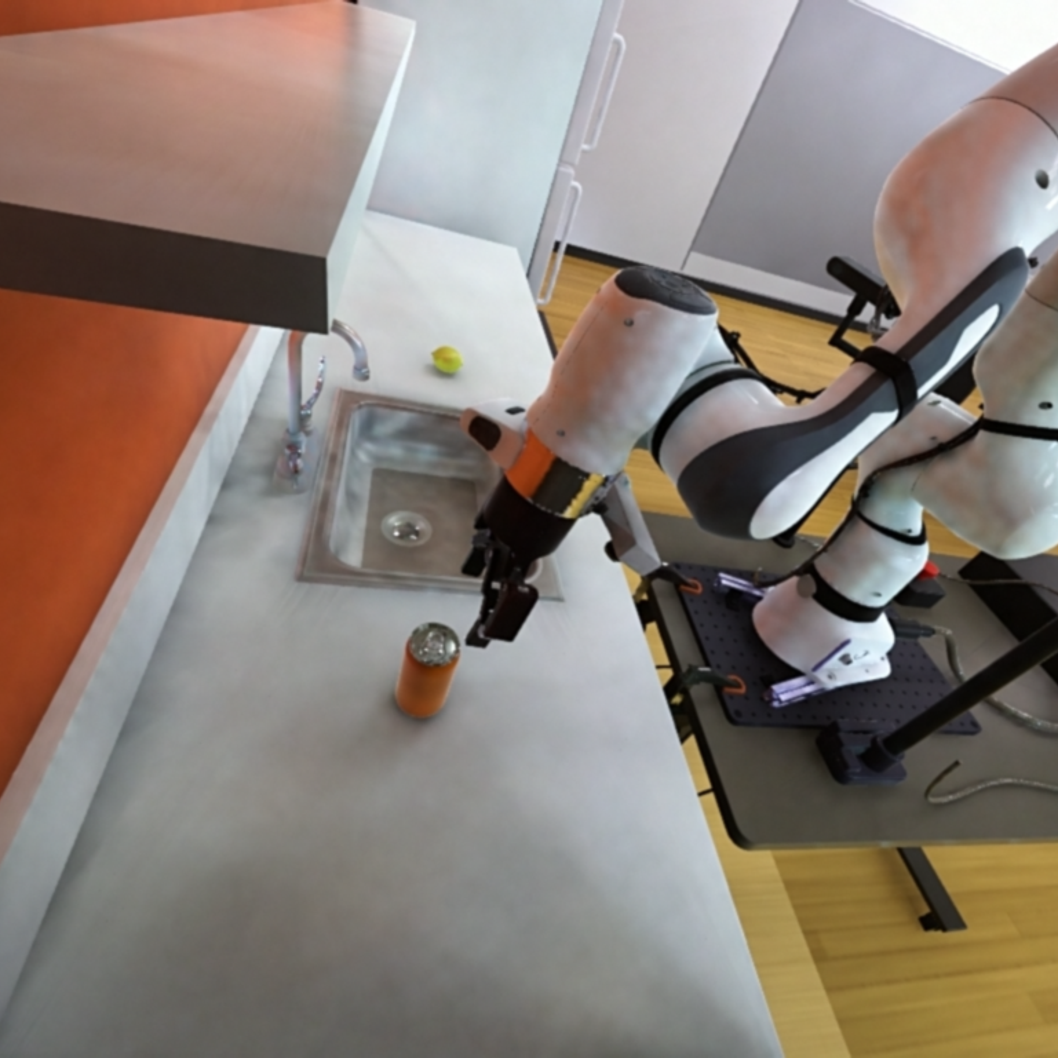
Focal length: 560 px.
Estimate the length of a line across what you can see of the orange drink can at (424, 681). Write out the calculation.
Actual size: about 11.0 cm
Edge pixels: (416, 716), (439, 622)
Apparent size = sqrt((439 - 416)^2 + (716 - 622)^2) = 97 px
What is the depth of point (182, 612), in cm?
63.8
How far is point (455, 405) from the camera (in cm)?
111.8
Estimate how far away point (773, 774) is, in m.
0.738
